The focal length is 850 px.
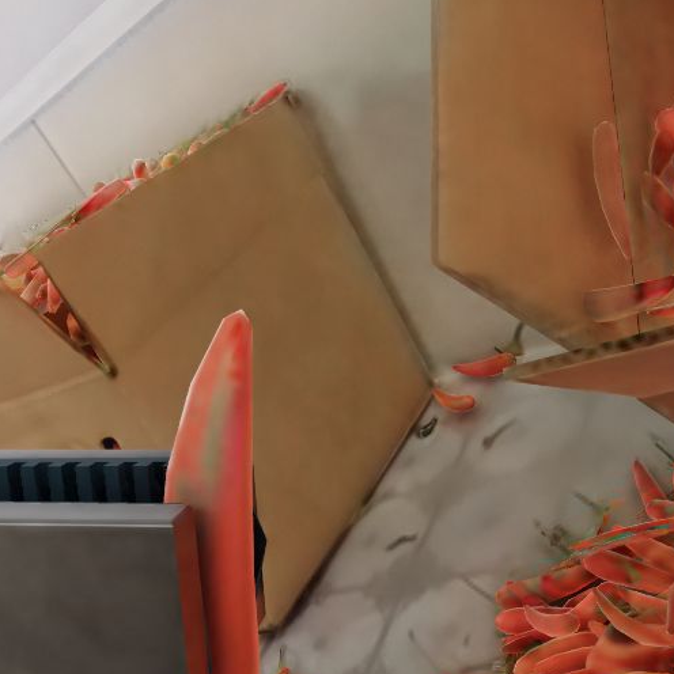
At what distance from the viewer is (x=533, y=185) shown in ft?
0.894

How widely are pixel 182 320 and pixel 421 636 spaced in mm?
217

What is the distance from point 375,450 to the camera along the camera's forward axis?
61.9 centimetres

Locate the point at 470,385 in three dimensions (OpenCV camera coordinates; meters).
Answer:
(0.099, 0.038, 0.667)

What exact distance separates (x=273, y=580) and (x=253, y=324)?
6.29 inches

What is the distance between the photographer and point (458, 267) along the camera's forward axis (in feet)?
0.779

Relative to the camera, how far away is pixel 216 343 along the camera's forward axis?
9.5 cm

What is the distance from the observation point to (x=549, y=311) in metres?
0.257

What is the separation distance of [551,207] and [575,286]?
2.6cm

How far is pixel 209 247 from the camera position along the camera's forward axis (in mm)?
514

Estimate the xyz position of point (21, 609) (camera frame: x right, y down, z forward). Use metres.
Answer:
(-0.033, 0.029, 0.085)

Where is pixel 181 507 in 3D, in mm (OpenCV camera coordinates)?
(-16, 18, 86)

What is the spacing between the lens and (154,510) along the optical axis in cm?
8.5

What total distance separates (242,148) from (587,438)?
10.73 inches

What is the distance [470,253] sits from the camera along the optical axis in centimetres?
24.3

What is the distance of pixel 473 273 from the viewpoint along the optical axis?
0.241 metres

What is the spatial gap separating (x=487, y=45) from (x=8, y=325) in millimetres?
272
